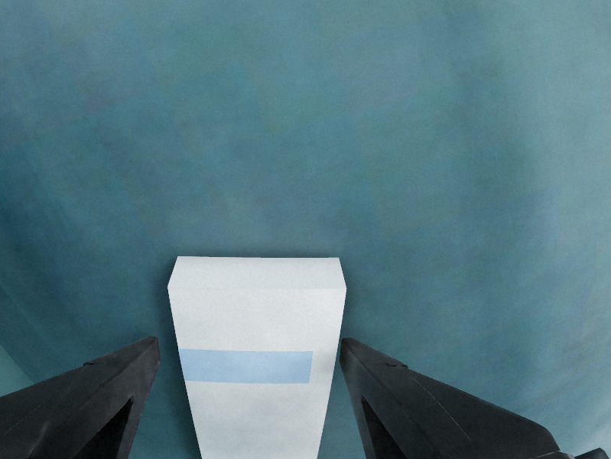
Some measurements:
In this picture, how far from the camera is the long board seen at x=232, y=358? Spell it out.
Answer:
one hundred thirty-one millimetres
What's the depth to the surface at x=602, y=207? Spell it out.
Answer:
one hundred thirty-four millimetres
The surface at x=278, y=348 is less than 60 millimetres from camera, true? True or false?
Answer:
false
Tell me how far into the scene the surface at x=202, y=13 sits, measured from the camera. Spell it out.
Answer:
ninety-three millimetres
